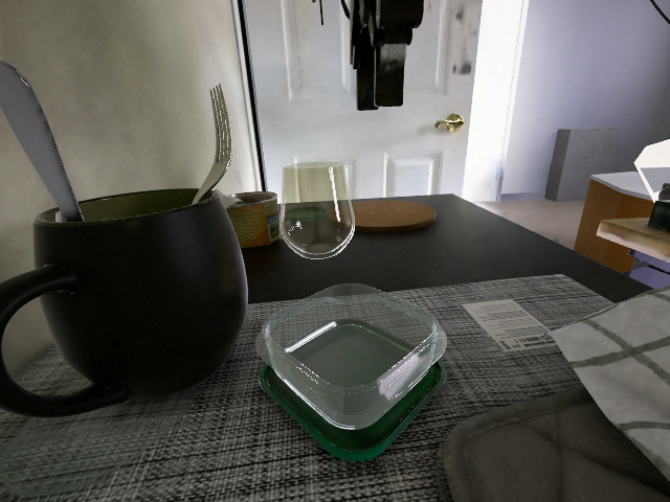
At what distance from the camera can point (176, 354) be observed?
0.528ft

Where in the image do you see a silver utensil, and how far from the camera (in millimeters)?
(18, 106), 111 millimeters

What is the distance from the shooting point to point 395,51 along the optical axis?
20.9cm

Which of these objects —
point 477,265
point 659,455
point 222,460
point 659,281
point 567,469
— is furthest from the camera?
point 659,281

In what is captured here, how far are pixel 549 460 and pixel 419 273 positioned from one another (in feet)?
0.69

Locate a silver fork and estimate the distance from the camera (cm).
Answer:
[224,119], 19.6 cm

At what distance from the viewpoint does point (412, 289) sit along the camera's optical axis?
0.30 m

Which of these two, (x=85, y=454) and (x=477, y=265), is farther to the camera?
(x=477, y=265)

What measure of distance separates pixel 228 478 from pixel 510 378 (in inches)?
6.36

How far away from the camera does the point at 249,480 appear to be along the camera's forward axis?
0.14 meters

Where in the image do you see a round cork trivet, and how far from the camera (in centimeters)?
[388, 211], 53.6 centimeters

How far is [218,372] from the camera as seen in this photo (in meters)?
0.20

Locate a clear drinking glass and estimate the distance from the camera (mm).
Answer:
[327, 224], 338 mm

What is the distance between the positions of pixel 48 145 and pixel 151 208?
0.10 meters

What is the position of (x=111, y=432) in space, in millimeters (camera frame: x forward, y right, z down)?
(165, -118, 96)

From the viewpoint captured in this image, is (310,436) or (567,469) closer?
(567,469)

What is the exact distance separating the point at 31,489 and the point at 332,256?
295 millimetres

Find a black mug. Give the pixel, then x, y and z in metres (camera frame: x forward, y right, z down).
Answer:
(135, 260), at (0.143, -0.091, 0.005)

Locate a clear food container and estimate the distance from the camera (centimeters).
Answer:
(371, 328), 22.1 centimeters

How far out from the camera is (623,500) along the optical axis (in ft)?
0.37

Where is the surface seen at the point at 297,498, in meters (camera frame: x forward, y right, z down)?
(0.131, -0.016, 0.103)

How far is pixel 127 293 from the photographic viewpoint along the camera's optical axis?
143 mm

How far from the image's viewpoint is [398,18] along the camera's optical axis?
0.19m
